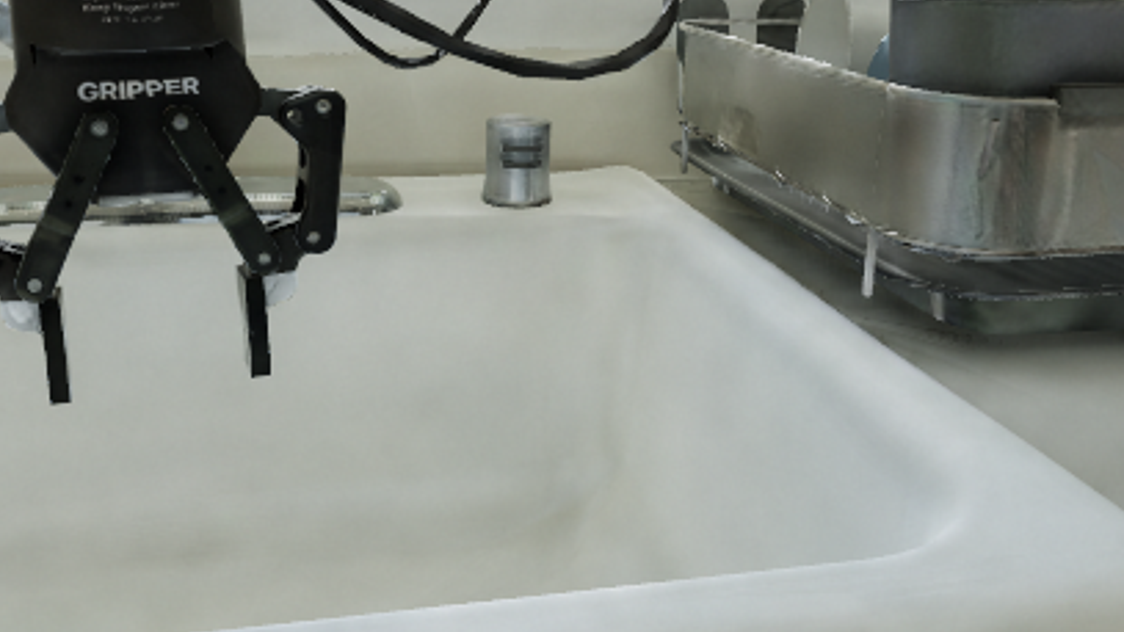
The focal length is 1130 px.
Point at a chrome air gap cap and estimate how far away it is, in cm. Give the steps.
Location: (515, 189)
Edge pixels: (516, 113), (516, 209)
Size in pixels = 209 - 113 = 96 px
Actual size ≈ 6.1 cm
Depth = focal length · actual size / size in pixels = 1130 · 6.1 / 96 = 71.8 cm
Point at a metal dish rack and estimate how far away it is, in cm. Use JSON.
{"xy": [802, 158], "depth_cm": 55.6}
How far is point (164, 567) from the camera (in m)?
0.651
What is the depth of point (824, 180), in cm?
53.3
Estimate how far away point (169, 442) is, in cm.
66.3
